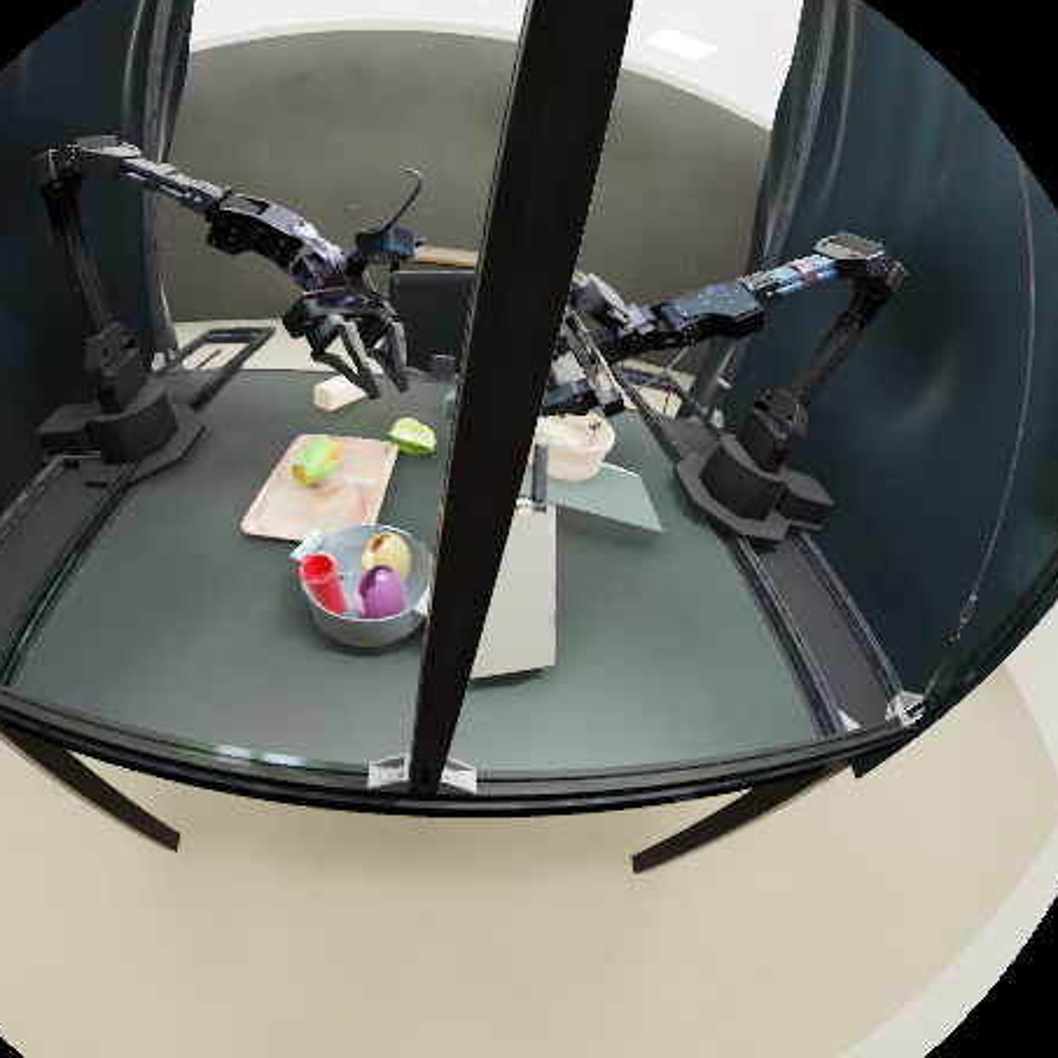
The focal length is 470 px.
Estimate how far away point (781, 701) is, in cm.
40.8
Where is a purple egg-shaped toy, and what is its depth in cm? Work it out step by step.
Position in the image: (391, 596)
Edge pixels: (380, 565), (380, 618)
Apparent size = 618 − 565 = 53 px
Actual size ≈ 4.2 cm
Distance = focal length × actual size / apparent size = 470 × 4.2 / 53 = 37.2 cm
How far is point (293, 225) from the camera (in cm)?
38.5
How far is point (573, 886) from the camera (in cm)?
86.4
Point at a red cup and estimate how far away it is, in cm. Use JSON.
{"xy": [316, 568], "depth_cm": 36.9}
